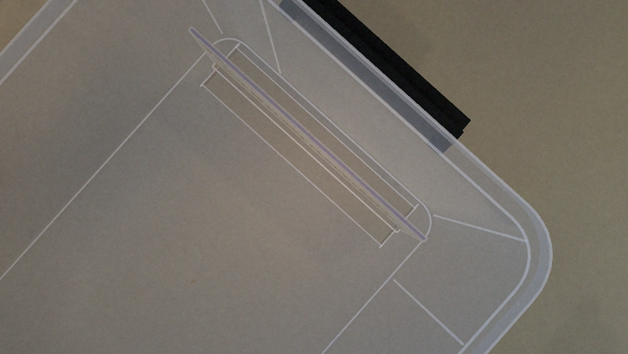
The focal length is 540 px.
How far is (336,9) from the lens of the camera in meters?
0.323

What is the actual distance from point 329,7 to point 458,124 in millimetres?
104

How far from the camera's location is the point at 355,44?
0.312m

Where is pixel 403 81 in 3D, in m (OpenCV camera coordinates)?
(0.052, -0.055, 0.312)

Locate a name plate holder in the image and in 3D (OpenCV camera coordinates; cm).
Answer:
[245, 91], at (-5.6, -7.0, 44.1)

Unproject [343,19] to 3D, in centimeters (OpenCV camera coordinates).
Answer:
(1.8, -9.4, 32.2)

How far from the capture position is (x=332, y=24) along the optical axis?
0.313 m

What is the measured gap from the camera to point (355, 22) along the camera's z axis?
1.060ft

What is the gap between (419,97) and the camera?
31.2 centimetres

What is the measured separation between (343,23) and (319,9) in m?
0.018

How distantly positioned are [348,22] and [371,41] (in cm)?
1.8

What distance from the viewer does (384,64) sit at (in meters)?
0.312

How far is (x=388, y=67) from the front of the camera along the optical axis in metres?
0.312

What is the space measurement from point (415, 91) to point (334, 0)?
0.242ft

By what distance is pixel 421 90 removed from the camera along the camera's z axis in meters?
0.322
